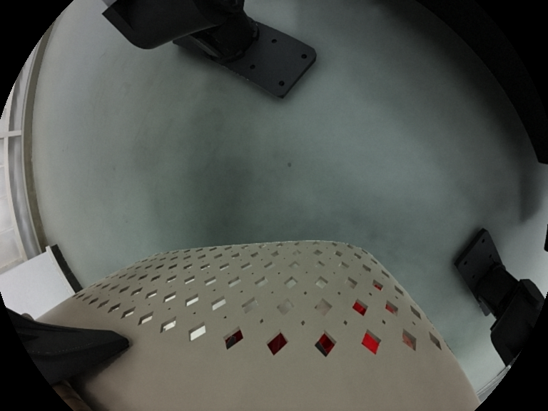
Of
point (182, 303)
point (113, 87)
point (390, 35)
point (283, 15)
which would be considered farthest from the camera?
point (113, 87)

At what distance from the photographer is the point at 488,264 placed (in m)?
0.155

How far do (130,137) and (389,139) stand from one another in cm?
37.4

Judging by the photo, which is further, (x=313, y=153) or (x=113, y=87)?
(x=113, y=87)

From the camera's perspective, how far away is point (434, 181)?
0.575ft

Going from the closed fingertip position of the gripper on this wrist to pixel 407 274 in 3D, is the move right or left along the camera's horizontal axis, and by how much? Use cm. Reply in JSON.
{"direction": "right", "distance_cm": 17.5}

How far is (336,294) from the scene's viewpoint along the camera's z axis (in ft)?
0.217

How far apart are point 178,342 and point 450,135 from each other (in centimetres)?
28.9

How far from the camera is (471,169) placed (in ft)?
0.512

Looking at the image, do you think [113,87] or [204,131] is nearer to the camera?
[204,131]

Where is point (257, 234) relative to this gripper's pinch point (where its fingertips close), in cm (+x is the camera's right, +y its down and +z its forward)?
(-2.0, -6.1, 12.7)

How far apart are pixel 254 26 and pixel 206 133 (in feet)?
0.470

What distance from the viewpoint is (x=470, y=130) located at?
0.145 meters

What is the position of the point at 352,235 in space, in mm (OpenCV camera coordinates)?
(91, 35, 214)

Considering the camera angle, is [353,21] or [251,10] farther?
[251,10]

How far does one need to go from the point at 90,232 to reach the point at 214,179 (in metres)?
0.449

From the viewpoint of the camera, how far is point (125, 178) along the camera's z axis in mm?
279

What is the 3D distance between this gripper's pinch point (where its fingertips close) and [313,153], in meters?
0.181

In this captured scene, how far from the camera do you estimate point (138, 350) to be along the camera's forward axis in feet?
0.127

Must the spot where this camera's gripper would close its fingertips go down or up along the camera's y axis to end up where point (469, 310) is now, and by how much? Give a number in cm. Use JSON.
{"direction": "down", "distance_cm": 8.8}

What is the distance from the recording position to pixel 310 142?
0.660 ft

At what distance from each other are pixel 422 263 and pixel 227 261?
241 mm

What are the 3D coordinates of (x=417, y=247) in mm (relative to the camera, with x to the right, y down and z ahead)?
(179, 53, 197)

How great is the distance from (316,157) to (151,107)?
254 mm

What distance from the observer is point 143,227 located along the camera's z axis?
29.3 centimetres

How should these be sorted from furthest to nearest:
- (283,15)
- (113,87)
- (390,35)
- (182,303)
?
(113,87), (283,15), (390,35), (182,303)

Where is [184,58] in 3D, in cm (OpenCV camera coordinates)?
(-12.7, -20.8, 20.6)
